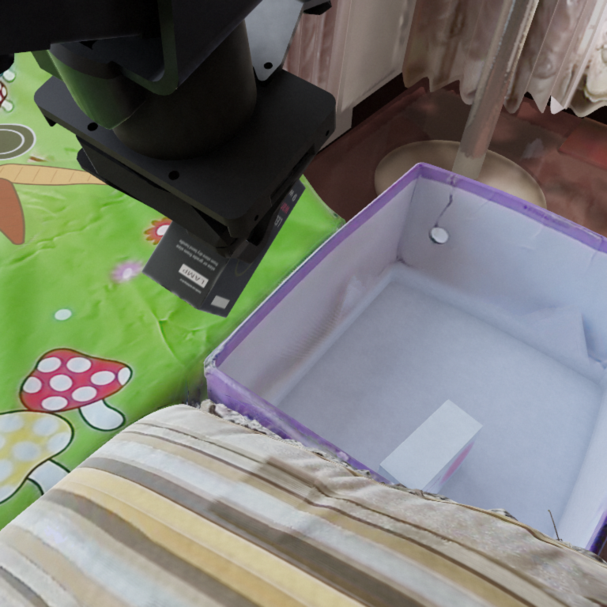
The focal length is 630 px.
Comparing the spot at pixel (515,600) and the large white carton at pixel (420,465), the smaller distance from the camera belongs to the spot at pixel (515,600).
Between the spot at pixel (333,324) and the spot at pixel (168,457), the one closer to the camera is the spot at pixel (168,457).
From the viewpoint of this photo, the spot at pixel (232,261) is 31.1 cm away.
The spot at pixel (318,467) is at a depth of 28.9 cm.
The straight-line distance between the large white carton at pixel (420,465) and the spot at pixel (333,324) is 16.9 cm.
Measured from the camera, the spot at pixel (579,397) is 58.8 cm away.
